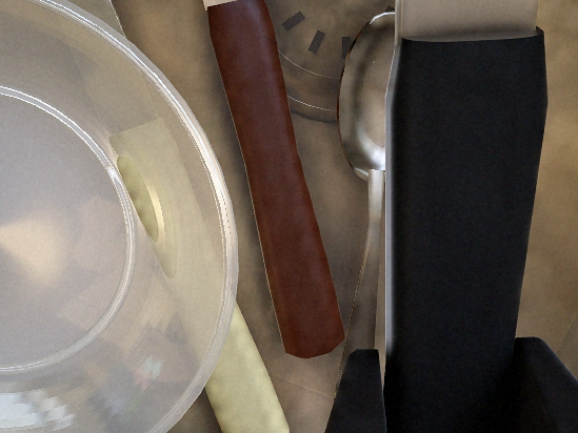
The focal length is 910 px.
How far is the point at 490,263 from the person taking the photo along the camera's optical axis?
0.094m

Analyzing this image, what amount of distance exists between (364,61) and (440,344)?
0.477ft

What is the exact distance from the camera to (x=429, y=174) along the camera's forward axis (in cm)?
8.9

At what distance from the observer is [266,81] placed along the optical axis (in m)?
0.225

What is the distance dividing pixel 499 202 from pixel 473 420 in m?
0.028

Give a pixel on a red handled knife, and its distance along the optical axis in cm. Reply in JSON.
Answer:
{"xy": [239, 50], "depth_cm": 22.3}

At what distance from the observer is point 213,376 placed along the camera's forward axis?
0.240m

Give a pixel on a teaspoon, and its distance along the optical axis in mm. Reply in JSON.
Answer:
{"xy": [374, 37], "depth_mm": 230}

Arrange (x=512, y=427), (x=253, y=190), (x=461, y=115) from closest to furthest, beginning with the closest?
(x=461, y=115) → (x=512, y=427) → (x=253, y=190)

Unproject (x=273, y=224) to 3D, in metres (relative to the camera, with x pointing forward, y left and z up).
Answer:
(0.232, 0.004, -0.002)

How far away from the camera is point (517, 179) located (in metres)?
0.090

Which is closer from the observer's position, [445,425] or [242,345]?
[445,425]

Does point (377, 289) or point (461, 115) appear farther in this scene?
point (377, 289)

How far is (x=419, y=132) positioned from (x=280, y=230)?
0.147 meters

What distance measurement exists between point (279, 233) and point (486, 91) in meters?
0.149

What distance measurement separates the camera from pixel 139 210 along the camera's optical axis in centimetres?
23.0

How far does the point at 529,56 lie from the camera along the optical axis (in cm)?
8.6

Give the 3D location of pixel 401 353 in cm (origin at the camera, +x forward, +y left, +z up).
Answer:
(10.0, -1.2, -1.5)

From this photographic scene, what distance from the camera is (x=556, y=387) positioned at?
93 millimetres
